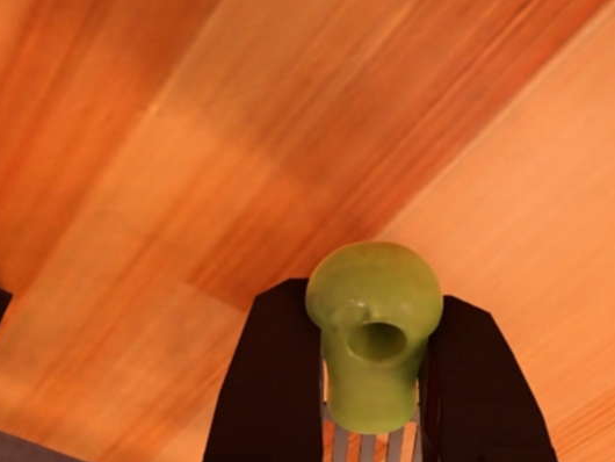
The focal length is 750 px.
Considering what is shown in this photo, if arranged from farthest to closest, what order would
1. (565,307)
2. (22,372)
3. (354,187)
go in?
(22,372) > (565,307) > (354,187)

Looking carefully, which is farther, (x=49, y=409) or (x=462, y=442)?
(x=49, y=409)

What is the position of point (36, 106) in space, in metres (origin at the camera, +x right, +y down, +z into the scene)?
(-0.057, -0.026, 0.163)

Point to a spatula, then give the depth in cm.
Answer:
[378, 286], 12.3 cm

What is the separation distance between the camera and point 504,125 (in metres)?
0.161

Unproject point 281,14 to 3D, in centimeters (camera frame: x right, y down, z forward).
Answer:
(-0.5, -4.2, 14.8)

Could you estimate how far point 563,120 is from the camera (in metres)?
0.160

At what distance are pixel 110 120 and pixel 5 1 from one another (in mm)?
30

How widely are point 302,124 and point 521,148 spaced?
4.8 centimetres

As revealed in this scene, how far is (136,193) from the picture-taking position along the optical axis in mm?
177

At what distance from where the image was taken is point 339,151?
0.167 meters

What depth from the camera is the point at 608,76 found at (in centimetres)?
15.3

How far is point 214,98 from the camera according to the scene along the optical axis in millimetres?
160

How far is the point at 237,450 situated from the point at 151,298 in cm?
9.4

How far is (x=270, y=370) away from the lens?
0.396 ft

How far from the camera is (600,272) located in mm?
187

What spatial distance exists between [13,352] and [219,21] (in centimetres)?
11.7

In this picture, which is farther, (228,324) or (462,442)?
(228,324)
